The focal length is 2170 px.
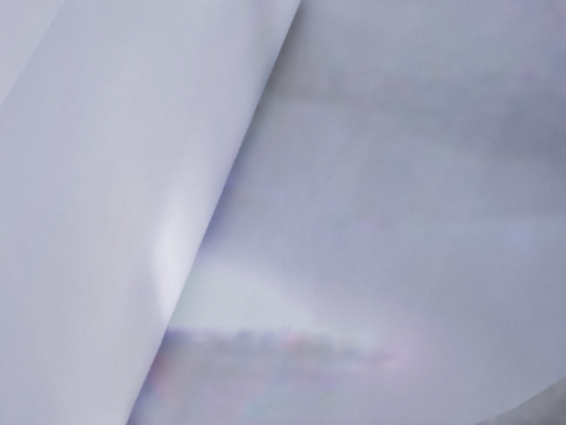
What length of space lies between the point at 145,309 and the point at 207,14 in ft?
0.178

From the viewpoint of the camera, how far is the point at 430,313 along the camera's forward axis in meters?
0.402

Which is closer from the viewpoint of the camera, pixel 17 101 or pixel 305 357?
pixel 17 101

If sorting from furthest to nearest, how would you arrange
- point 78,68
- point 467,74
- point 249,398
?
1. point 467,74
2. point 249,398
3. point 78,68

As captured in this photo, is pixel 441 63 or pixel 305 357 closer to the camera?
pixel 305 357

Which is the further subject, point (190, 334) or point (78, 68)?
point (190, 334)

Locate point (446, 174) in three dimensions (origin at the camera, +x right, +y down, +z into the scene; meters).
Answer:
(0.031, -0.007, 0.417)

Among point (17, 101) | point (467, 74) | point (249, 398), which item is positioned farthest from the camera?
point (467, 74)

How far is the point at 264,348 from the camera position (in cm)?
40.2

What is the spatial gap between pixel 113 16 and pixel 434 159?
0.112m

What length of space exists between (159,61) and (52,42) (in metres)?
0.055

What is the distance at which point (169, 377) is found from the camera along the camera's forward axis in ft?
1.318

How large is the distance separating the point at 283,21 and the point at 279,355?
0.072 m

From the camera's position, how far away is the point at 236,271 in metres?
0.412

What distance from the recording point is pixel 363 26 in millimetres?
438

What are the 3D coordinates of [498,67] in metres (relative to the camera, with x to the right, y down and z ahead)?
(0.043, -0.029, 0.429)

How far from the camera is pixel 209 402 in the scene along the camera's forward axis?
398 millimetres

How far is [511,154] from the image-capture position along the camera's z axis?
1.370ft

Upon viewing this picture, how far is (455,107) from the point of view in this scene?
425 mm

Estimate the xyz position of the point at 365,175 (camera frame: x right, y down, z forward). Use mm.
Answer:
(16, -7, 419)

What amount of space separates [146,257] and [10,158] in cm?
8.3

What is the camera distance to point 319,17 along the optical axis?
1.445 feet

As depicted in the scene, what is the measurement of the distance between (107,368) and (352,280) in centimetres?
5.6
